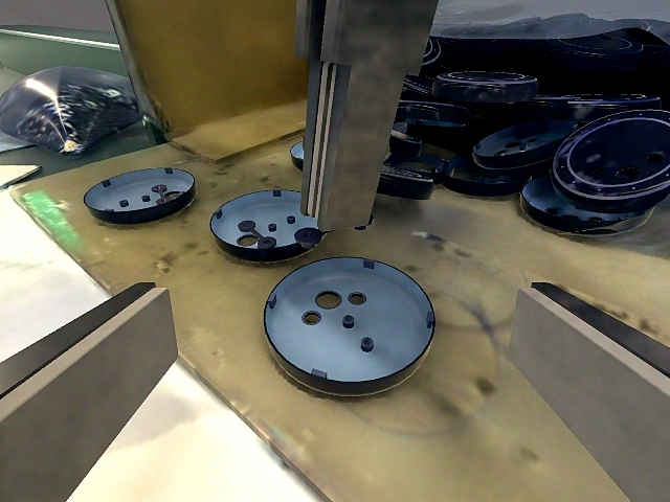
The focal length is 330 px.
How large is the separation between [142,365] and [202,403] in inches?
2.56

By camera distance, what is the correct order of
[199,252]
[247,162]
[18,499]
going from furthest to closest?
[247,162] → [199,252] → [18,499]

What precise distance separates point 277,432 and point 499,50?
298 millimetres

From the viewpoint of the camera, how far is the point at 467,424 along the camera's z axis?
0.106 m

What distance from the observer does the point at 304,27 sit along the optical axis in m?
0.090

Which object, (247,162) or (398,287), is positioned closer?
(398,287)

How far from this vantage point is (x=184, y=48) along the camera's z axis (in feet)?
1.054

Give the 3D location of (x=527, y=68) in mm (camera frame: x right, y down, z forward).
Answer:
(157, -149, 273)

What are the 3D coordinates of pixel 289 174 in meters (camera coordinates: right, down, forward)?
(-0.036, -0.061, 0.265)

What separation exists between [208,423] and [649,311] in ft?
0.604

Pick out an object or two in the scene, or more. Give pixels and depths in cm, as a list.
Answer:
- small dark disc (308, 235): 11.9 cm

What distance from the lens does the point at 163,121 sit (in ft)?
1.090

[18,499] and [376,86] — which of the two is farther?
[376,86]

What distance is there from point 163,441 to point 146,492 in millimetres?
14

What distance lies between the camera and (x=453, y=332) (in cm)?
13.6

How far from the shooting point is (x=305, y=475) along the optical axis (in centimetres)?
9.4

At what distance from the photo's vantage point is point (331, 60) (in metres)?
0.082

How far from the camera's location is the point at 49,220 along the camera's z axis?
8.21 inches
